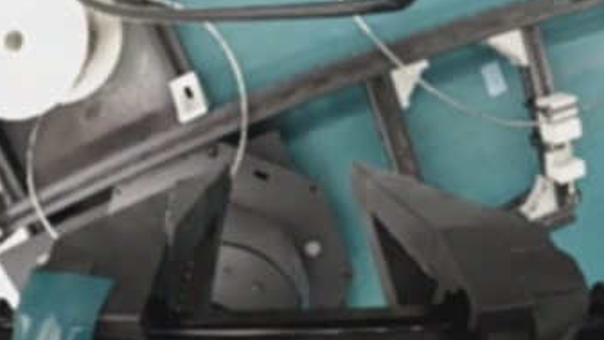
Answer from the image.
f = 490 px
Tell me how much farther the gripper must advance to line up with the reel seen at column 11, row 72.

5.5 inches

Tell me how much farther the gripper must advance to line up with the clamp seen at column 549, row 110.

6.2 inches

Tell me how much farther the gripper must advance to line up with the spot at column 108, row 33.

8.7 inches

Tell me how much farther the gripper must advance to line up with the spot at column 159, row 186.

6.3 inches

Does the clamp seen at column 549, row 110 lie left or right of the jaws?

right

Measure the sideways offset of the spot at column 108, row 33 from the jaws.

5.2 inches left

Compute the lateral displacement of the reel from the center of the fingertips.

6.9 inches left

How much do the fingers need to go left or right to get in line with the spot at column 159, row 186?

3.6 inches left

